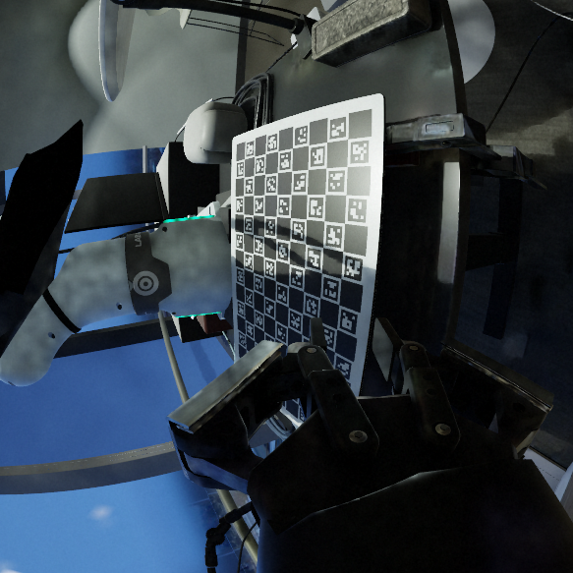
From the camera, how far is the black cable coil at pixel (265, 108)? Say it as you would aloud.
Thirty-seven centimetres.
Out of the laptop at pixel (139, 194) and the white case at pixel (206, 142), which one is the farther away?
The laptop.
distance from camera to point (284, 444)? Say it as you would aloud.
Seven centimetres.
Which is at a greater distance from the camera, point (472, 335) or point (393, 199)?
Point (472, 335).
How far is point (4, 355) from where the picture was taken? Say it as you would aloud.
Twenty-three centimetres.
